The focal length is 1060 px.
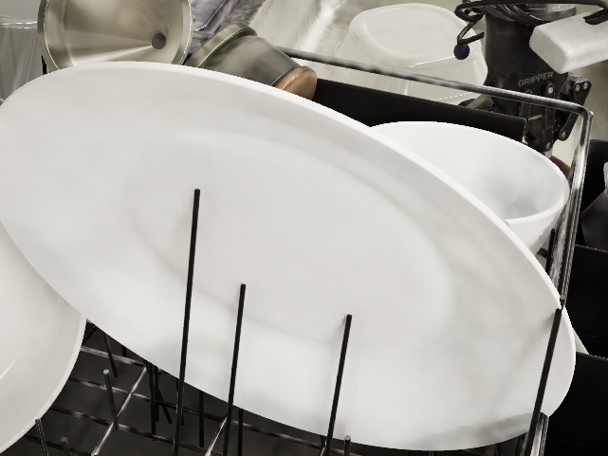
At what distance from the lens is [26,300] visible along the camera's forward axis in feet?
1.654

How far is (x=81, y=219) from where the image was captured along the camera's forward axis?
43.8 centimetres

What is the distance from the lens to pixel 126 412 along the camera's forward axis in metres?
0.598

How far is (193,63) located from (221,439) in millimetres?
207

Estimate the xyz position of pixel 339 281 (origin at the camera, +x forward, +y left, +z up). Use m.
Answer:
(0.418, -0.014, -0.021)

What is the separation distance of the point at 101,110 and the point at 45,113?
2.2cm

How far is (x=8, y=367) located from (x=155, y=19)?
214mm

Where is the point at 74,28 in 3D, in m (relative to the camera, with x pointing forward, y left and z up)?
(0.569, 0.125, 0.109)

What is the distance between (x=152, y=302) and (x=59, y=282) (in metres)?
0.042

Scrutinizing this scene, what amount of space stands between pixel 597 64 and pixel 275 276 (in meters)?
0.894

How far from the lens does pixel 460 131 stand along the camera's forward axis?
0.588 metres

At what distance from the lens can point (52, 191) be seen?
0.420 m

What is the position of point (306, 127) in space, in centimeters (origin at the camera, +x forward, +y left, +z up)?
(31.8, -0.1, 3.0)

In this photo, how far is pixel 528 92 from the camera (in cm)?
90.2

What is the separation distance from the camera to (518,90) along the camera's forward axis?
90.4 cm

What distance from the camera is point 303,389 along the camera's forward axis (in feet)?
1.586

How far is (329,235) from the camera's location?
39.4 cm
